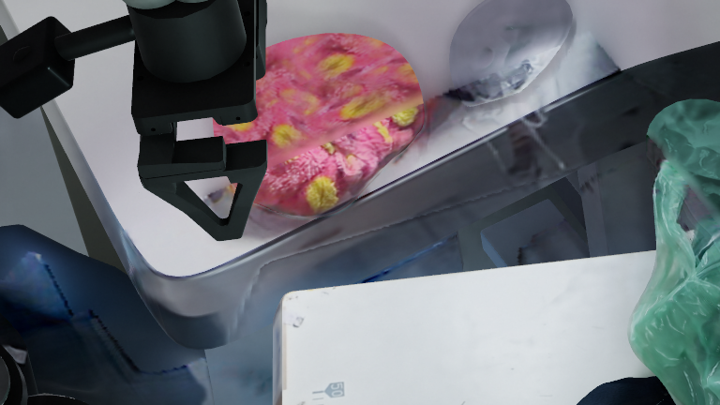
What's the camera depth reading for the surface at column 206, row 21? Around 4.4 ft.
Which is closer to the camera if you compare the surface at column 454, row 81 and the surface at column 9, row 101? The surface at column 9, row 101.
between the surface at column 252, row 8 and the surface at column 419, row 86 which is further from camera The surface at column 419, row 86.
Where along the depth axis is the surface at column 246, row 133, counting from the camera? Around 5.5 ft.
